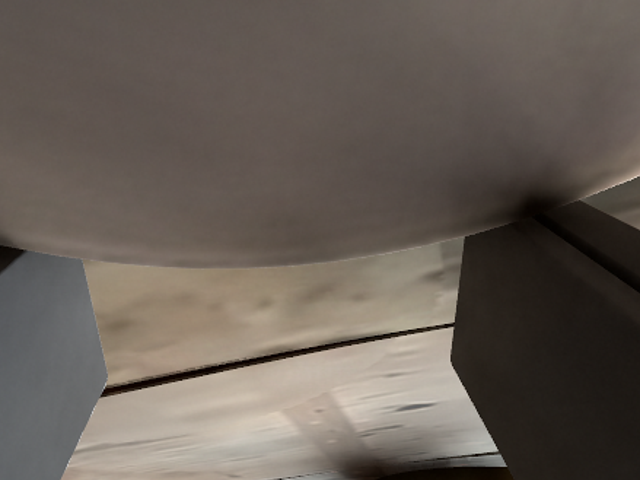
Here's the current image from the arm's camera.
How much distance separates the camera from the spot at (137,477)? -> About 19.3 cm from the camera.
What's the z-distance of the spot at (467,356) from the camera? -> Close to 6.6 cm.
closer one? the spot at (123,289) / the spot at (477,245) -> The spot at (477,245), I think.
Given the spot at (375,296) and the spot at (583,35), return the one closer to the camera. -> The spot at (583,35).
